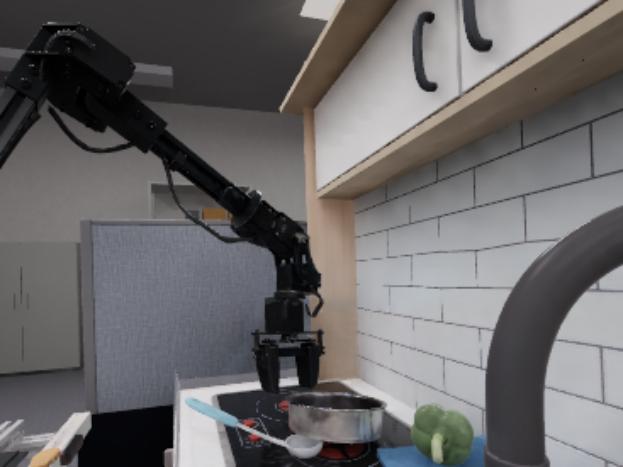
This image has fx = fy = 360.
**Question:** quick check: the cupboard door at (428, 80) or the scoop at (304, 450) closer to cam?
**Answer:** The scoop.

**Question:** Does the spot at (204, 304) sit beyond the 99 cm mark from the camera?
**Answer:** No.

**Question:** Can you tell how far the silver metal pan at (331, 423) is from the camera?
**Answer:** Roughly 29.2 cm.

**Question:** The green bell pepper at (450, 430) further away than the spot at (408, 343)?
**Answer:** No.

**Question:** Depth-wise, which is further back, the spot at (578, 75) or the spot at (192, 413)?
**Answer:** The spot at (192, 413).

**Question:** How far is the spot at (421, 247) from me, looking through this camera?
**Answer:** Roughly 42.3 cm.

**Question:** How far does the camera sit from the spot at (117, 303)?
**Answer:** Roughly 55.3 cm.

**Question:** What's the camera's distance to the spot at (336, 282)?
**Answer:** Roughly 55.7 cm.

